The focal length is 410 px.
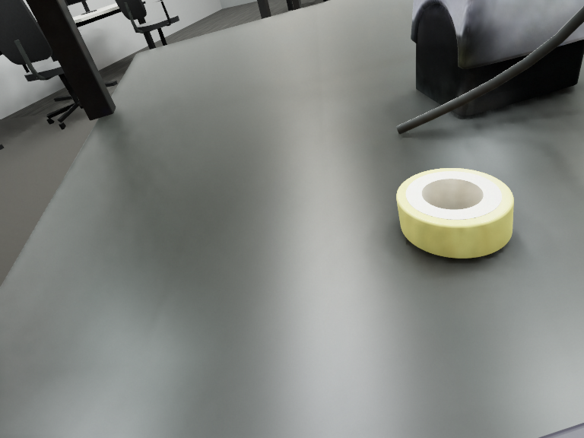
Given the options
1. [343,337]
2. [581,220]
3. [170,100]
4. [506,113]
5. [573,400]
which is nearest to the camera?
[573,400]

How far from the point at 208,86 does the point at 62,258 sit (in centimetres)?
26.8

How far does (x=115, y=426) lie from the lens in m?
0.126

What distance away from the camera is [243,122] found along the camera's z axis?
0.318 m

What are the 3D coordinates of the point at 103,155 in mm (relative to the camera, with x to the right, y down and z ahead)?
(-149, -50, 324)

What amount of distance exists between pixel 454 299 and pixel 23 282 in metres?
0.198

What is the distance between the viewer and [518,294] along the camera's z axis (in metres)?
0.134

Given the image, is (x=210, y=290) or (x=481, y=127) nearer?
(x=210, y=290)

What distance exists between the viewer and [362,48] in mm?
418

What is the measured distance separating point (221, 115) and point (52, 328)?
0.720 ft

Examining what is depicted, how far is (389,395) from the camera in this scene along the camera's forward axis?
0.115 m

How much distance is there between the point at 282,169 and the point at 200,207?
0.172ft

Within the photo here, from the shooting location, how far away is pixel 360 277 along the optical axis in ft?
0.509

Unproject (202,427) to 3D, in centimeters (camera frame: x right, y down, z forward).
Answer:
(-2.6, 6.1, 12.0)

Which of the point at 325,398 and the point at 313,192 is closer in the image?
the point at 325,398

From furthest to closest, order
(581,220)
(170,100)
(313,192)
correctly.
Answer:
(170,100)
(313,192)
(581,220)

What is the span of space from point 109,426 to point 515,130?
229mm

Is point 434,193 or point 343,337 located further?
point 434,193

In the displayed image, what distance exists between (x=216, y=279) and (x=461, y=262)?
0.319 feet

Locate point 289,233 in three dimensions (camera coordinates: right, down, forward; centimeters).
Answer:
(-0.1, 0.6, 18.8)

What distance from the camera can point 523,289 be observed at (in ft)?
0.443

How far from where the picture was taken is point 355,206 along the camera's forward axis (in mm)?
194

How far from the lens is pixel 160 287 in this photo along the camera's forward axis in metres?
0.176
